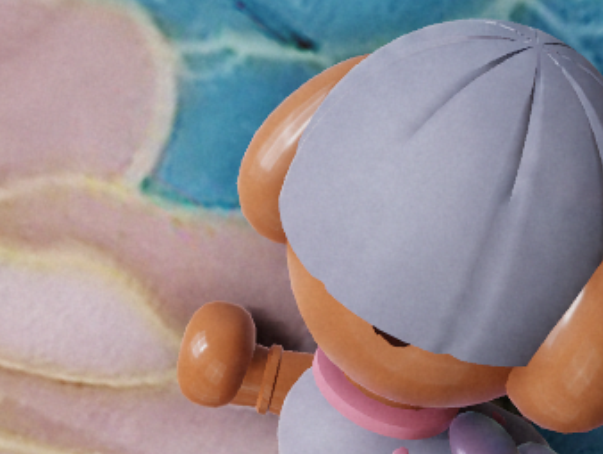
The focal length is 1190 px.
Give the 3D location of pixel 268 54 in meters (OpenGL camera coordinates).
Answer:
(-0.004, 0.020, -0.138)

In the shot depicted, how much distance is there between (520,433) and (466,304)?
1.51 inches

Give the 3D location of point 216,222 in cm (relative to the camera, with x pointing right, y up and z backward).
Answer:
(-1.1, 0.1, -15.1)

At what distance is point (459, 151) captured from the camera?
0.353 feet

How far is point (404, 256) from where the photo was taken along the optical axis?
10.9 centimetres

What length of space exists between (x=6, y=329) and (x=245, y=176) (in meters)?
0.048

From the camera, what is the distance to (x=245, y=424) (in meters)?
0.163

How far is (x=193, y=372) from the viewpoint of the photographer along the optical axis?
14.5 centimetres

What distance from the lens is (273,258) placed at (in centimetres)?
15.1

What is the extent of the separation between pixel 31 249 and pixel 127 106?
0.024 metres

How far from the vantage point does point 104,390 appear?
0.162 m

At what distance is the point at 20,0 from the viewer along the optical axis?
5.32 inches

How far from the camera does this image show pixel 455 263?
0.108m

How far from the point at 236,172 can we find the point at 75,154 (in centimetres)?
2.0

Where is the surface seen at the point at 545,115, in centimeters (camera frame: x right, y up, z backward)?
(2.3, 1.0, -10.9)

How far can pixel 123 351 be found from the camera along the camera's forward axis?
0.520ft
